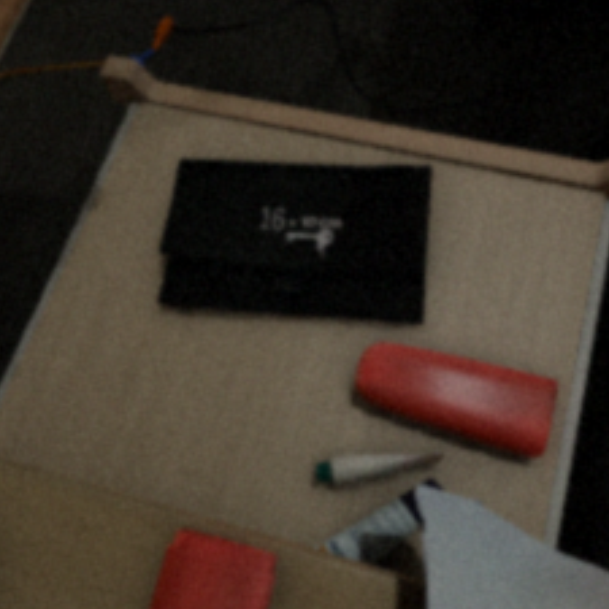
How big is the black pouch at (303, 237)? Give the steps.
Actual span ~ 16.5 cm
Edges: (163, 230), (427, 245)
Span in pixels = sqrt((427 - 163)**2 + (245 - 230)**2) = 264 px
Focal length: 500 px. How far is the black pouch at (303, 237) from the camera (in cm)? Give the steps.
Distance from the camera = focal length * actual span / span in pixels = 500 * 16.5 / 264 = 31.2 cm
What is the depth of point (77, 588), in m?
0.209
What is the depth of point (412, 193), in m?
0.305
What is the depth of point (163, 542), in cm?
21.1
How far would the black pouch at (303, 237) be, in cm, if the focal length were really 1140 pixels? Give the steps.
Distance from the camera = focal length * actual span / span in pixels = 1140 * 16.5 / 264 = 71.2 cm
